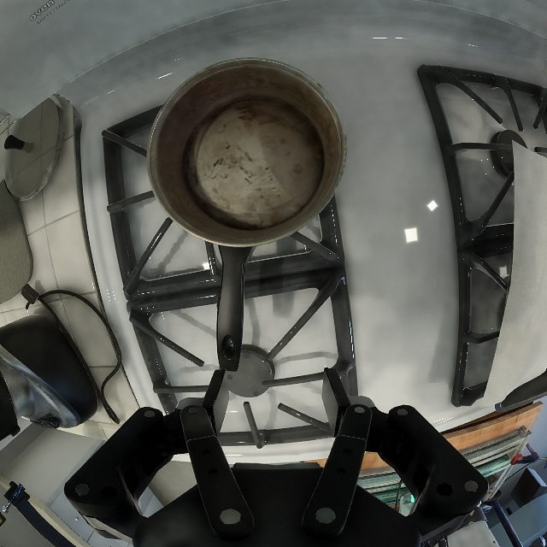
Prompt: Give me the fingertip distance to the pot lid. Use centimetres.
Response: The gap is 42.9 centimetres.

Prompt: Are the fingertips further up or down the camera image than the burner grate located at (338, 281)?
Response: The fingertips are further down in the camera image.

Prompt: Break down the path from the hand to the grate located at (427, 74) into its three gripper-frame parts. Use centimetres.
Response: 18.1 centimetres to the right, 28.1 centimetres up and 12.1 centimetres forward, relative to the hand.

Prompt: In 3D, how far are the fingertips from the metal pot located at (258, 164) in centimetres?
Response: 19.0 centimetres, roughly.

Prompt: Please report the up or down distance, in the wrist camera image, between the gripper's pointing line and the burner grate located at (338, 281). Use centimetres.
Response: I'd say 3.5 centimetres up.

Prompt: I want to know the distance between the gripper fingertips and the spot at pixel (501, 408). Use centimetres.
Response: 29.7 centimetres.

